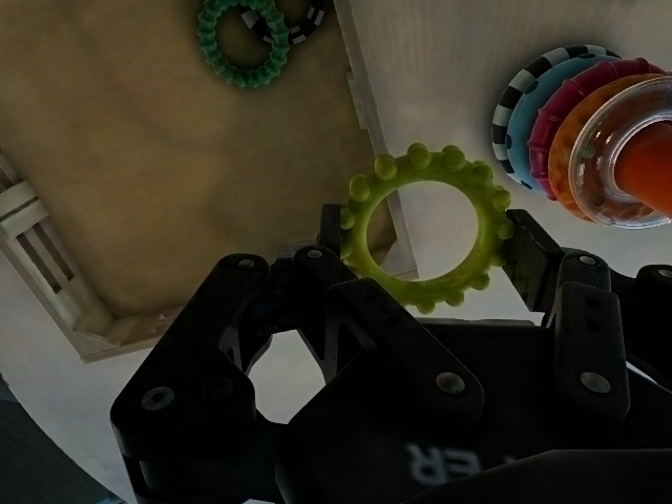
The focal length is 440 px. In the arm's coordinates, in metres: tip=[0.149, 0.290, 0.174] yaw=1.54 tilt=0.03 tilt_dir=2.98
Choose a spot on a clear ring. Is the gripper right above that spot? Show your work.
Clear ring: pixel (603, 124)
Going straight down, the gripper lands at: (384, 139)
Error right in the picture ≈ 0.103 m
Error up in the picture ≈ 0.026 m
Picture right, in the arm's axes = (cos(yaw), sin(yaw)) = (cos(1.54), sin(1.54)) = (0.031, 1.000)
Picture up, in the arm's axes = (-sin(yaw), cos(yaw)) = (-1.000, 0.031)
Move = error right × picture right + error up × picture up = 0.103 × (0.031, 1.000) + 0.026 × (-1.000, 0.031) = (-0.023, 0.104) m
Target = tip + move = (0.149, 0.290) + (-0.023, 0.104) = (0.126, 0.394) m
Distance to move = √((-0.023)² + 0.104²) = 0.107 m
Lined up (within 0.02 m)? 0.107 ≥ 0.02, so no
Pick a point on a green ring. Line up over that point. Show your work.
Green ring: pixel (279, 57)
Going straight down, the gripper lands at: (384, 139)
Error right in the picture ≈ -0.072 m
Error up in the picture ≈ 0.047 m
Picture right, in the arm's axes = (cos(yaw), sin(yaw)) = (cos(1.54), sin(1.54)) = (0.031, 1.000)
Picture up, in the arm's axes = (-sin(yaw), cos(yaw)) = (-1.000, 0.031)
Move = error right × picture right + error up × picture up = -0.072 × (0.031, 1.000) + 0.047 × (-1.000, 0.031) = (-0.049, -0.071) m
Target = tip + move = (0.149, 0.290) + (-0.049, -0.071) = (0.100, 0.219) m
Distance to move = √((-0.049)² + (-0.071)²) = 0.086 m
Lined up already (within 0.02 m)? 0.086 ≥ 0.02, so no
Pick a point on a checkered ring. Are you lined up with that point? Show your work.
Checkered ring: pixel (318, 9)
Going straight down, the gripper lands at: (384, 139)
Error right in the picture ≈ -0.046 m
Error up in the picture ≈ 0.077 m
Picture right, in the arm's axes = (cos(yaw), sin(yaw)) = (cos(1.54), sin(1.54)) = (0.031, 1.000)
Picture up, in the arm's axes = (-sin(yaw), cos(yaw)) = (-1.000, 0.031)
Move = error right × picture right + error up × picture up = -0.046 × (0.031, 1.000) + 0.077 × (-1.000, 0.031) = (-0.078, -0.044) m
Target = tip + move = (0.149, 0.290) + (-0.078, -0.044) = (0.071, 0.246) m
Distance to move = √((-0.078)² + (-0.044)²) = 0.090 m
Lined up (within 0.02 m)? 0.090 ≥ 0.02, so no
